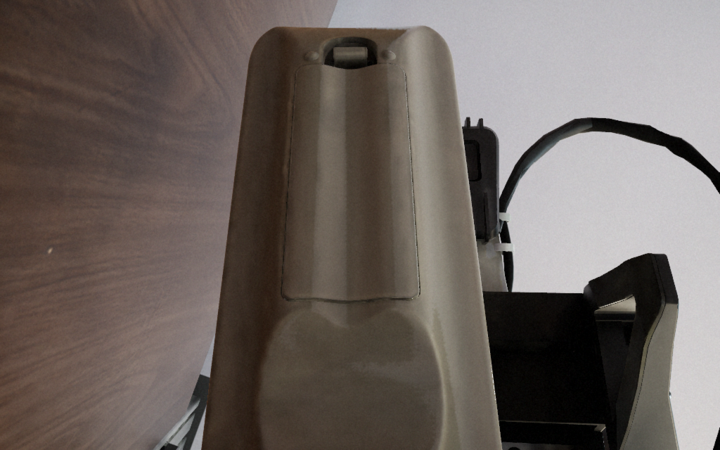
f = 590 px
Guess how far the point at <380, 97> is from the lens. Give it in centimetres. The depth is 12.3 centimeters.
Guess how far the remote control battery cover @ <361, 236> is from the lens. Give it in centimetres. The depth is 10.7 centimeters.
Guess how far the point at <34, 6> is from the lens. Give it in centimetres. The depth is 15.3 centimeters.
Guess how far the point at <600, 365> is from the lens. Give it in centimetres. The depth is 19.7 centimeters.
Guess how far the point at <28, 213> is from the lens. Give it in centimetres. The depth is 18.6 centimeters.
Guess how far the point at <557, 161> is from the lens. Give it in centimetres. The depth is 71.4 centimeters.
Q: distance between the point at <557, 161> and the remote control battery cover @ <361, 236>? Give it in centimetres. My estimate is 65.6 centimeters.
